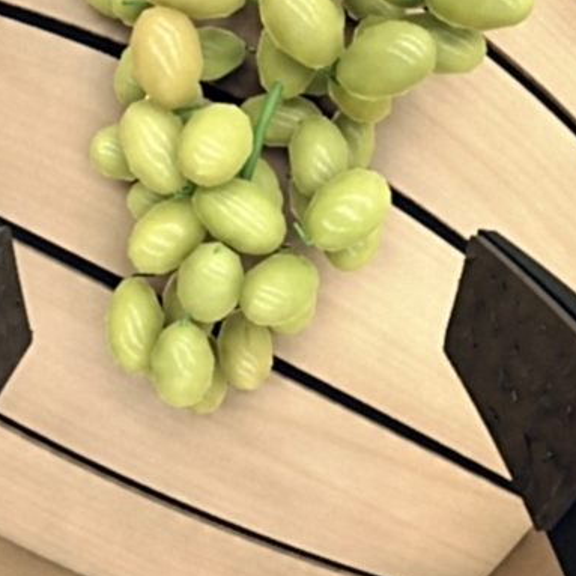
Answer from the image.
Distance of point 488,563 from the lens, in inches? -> I'd estimate 8.3 in.
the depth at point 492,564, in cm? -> Its depth is about 21.1 cm.
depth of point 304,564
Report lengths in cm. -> It's roughly 19.2 cm from the lens.
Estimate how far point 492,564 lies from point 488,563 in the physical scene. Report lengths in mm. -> Roughly 4 mm.
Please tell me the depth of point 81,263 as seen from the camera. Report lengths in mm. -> About 157 mm.
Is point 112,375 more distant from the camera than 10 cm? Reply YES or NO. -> YES
